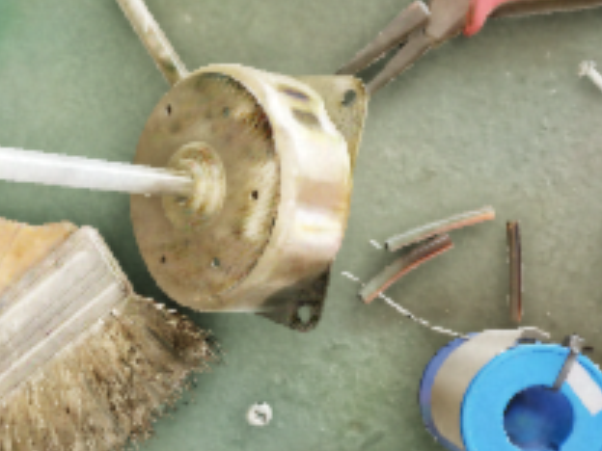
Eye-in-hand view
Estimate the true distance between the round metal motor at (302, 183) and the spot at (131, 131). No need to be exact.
Estimated: 10 centimeters.
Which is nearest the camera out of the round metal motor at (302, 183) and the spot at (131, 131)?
the round metal motor at (302, 183)
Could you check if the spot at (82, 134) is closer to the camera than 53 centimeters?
yes
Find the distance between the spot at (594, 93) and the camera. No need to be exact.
Roughly 26 centimeters from the viewpoint.
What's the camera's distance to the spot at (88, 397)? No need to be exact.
19 centimeters, roughly.
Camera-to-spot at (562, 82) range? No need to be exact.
Depth: 25 centimeters.
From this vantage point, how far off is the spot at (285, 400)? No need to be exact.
Depth: 23 centimeters.
